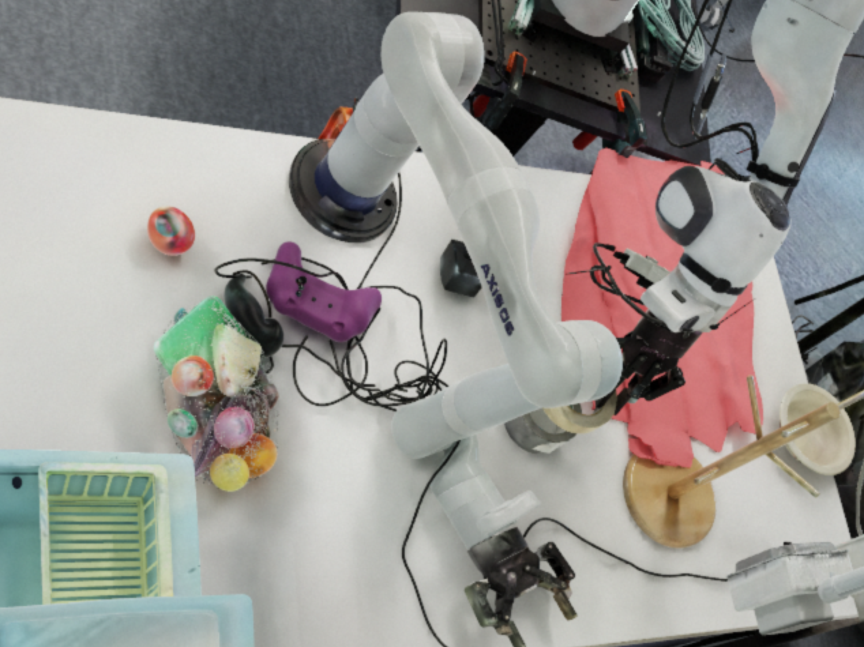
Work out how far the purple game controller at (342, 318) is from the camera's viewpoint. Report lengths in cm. around 144 cm
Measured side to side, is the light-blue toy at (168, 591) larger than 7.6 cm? yes
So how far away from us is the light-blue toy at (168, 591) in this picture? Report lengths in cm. around 116 cm
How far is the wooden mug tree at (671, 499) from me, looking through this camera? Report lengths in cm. around 164 cm
